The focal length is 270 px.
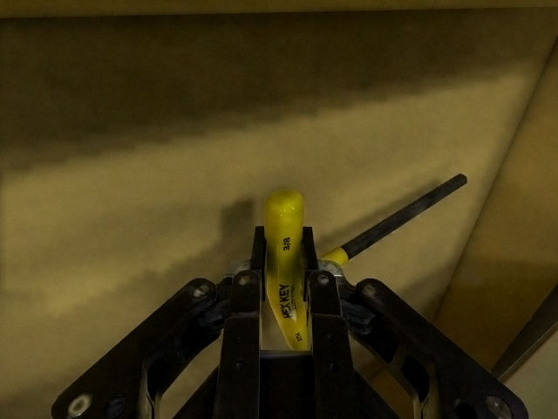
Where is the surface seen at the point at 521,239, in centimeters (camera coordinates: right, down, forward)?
(29.0, 3.6, 31.8)

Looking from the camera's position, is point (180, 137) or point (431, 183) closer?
point (180, 137)

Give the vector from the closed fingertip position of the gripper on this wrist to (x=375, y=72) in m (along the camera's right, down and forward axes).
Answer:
(0.057, -0.101, 0.005)

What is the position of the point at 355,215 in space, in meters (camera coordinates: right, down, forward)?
(0.063, 0.005, 0.220)

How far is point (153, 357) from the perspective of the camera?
0.294 ft

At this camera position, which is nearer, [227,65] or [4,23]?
[4,23]

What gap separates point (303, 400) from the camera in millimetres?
76

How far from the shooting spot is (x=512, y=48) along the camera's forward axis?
0.219m

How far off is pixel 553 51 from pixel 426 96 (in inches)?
6.71

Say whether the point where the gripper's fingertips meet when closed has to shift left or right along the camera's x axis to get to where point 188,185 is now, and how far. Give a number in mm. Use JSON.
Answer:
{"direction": "left", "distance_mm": 49}

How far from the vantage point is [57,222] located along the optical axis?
0.117 m

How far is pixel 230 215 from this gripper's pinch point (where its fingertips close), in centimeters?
3.4

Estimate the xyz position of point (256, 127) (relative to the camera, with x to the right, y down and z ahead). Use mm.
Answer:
(-12, -43, 142)

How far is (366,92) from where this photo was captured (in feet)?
0.547

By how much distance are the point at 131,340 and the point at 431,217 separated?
296 millimetres

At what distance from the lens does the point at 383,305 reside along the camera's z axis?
4.01 inches

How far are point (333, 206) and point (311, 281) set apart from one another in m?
0.099

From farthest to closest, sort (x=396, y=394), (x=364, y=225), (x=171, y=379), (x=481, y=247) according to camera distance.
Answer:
(x=396, y=394)
(x=481, y=247)
(x=364, y=225)
(x=171, y=379)

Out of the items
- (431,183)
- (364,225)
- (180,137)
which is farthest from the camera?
(431,183)

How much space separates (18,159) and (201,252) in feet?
0.302

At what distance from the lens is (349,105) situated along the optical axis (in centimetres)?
16.5

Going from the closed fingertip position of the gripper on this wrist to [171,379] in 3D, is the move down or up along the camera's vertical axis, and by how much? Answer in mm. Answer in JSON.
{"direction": "down", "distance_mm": 47}

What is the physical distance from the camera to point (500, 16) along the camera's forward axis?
19.4cm

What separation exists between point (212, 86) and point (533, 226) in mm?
377

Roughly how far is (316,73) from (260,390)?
0.477 ft

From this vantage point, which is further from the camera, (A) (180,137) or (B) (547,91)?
(B) (547,91)

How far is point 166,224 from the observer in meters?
0.142
